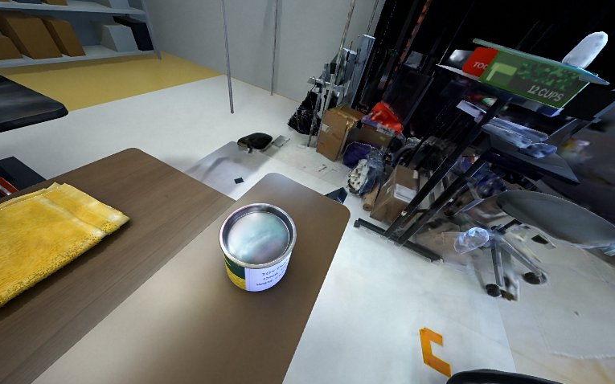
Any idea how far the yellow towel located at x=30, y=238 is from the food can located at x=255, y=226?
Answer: 36.4 cm
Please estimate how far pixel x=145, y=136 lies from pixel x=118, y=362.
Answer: 197.4 cm
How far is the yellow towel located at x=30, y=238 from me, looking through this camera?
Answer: 27.7 cm
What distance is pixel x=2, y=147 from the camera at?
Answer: 125.7 cm
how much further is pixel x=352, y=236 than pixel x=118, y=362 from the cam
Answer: 114.2 cm
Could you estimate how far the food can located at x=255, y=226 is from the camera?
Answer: 18.3 cm
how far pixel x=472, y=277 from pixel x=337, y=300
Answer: 93.0 cm
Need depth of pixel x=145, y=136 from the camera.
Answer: 159.2 cm
